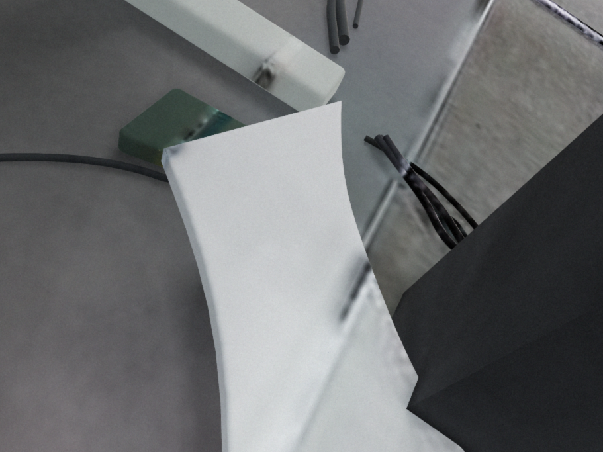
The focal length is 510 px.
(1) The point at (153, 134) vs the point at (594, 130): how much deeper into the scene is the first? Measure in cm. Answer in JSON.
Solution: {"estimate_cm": 13.7}
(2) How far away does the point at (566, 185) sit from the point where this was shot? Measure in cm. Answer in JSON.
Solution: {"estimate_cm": 23.4}
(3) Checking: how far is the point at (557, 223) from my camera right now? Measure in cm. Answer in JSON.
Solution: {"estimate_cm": 21.7}
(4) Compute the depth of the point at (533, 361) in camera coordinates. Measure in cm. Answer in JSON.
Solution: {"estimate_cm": 18.0}
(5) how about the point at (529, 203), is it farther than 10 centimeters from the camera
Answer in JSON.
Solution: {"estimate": true}
